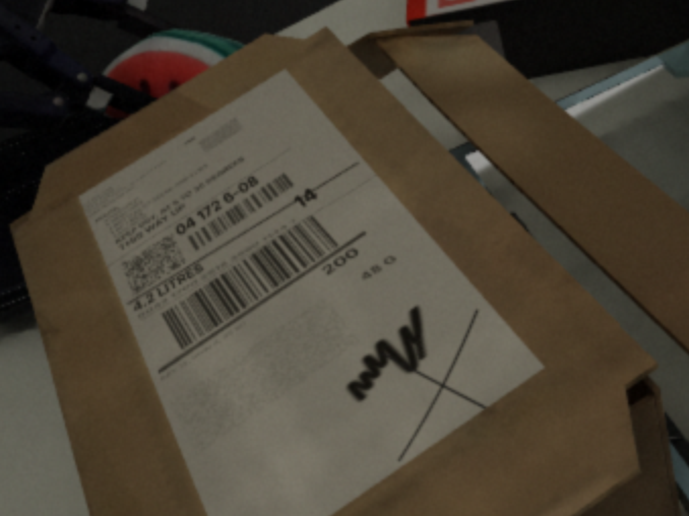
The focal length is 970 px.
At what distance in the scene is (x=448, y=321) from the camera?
294 millimetres

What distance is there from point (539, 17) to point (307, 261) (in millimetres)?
263

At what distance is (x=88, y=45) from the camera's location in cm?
240.4

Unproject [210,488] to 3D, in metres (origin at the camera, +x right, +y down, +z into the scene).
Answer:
(-0.039, 0.067, 0.289)

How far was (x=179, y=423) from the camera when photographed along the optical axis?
31.1 cm

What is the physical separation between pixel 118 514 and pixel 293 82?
0.631ft

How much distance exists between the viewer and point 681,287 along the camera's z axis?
306mm

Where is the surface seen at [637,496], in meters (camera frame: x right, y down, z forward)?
(0.091, 0.074, 0.296)

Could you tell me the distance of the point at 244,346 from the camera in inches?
12.65

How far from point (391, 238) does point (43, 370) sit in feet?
0.865

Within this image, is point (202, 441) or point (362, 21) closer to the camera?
point (202, 441)

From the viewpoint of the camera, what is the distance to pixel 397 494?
0.263 meters

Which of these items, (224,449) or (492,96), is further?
(492,96)

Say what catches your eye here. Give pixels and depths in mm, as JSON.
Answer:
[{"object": "cardboard box", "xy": [454, 393], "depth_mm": 276}]

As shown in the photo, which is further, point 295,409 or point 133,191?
point 133,191

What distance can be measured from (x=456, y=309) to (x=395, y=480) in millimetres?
58

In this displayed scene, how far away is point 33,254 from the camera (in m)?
0.400

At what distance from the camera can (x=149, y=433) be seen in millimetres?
314
